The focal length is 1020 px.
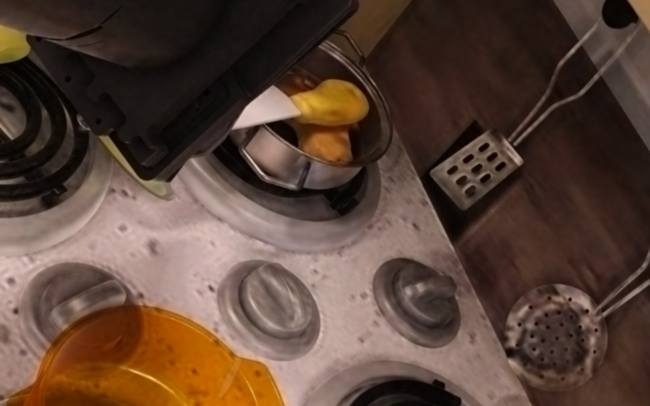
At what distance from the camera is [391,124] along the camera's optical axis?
0.540 meters

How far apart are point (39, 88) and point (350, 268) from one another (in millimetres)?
181

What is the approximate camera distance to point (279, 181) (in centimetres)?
47.2

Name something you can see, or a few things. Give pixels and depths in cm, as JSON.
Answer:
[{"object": "white utensil", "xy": [273, 103], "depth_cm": 49.5}, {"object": "silver round skimmer", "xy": [531, 297], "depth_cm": 51.7}, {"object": "silver slotted spatula", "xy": [467, 201], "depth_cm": 54.7}, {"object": "stove knob", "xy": [276, 296], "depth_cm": 46.9}]

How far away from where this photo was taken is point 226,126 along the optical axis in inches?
16.90

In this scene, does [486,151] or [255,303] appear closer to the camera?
[255,303]

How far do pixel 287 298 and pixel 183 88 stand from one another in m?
0.151

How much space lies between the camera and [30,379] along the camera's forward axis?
0.394 m

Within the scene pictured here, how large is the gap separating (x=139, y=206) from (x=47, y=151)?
0.179 feet

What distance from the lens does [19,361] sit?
39.6 cm

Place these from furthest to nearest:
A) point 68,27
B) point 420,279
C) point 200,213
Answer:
1. point 420,279
2. point 200,213
3. point 68,27

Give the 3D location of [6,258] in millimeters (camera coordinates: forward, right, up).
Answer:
(422, -133, -23)

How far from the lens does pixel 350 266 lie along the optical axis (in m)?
0.531

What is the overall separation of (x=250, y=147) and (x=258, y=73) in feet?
0.464

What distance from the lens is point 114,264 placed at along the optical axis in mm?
450

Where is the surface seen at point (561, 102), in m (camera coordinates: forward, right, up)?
(0.516, 0.119, 0.051)

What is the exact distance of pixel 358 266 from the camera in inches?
21.03
